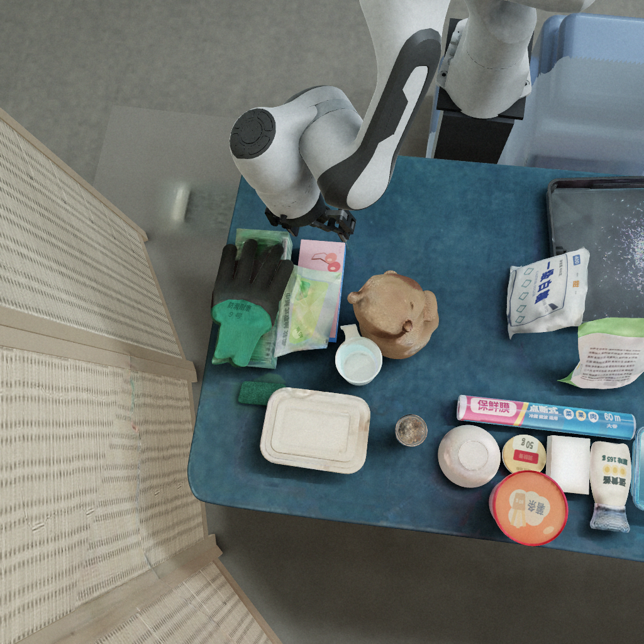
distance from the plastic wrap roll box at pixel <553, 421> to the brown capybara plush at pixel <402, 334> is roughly 0.313 meters
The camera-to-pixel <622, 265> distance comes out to 1.234 meters.
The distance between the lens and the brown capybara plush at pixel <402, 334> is 1.073 meters.
